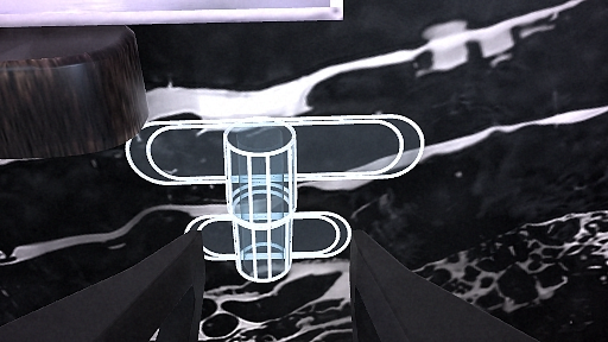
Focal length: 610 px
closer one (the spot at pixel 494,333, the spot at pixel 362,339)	spot at pixel 494,333
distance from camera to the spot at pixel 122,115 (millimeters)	136
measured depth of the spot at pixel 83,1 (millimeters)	101
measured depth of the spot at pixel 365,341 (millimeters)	131
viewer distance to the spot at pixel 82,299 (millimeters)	96
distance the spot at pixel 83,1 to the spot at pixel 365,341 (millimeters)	87
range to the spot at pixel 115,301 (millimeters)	95
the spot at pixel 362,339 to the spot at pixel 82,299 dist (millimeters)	62
